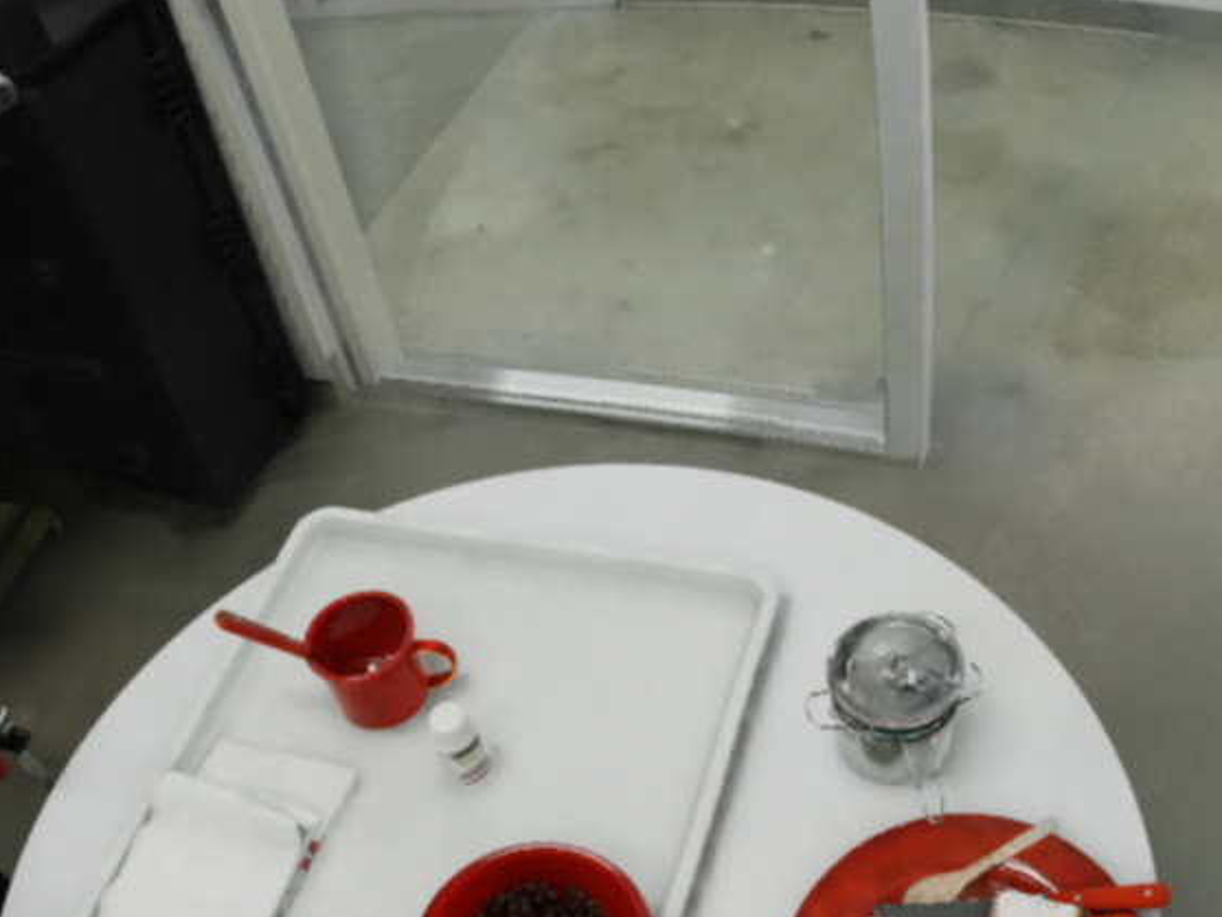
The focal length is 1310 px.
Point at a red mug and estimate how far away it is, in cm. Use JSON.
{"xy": [352, 630], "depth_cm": 108.3}
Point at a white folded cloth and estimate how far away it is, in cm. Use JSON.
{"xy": [167, 898], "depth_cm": 98.3}
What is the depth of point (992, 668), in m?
0.972
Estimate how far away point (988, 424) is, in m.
2.115
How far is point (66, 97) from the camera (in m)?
1.789
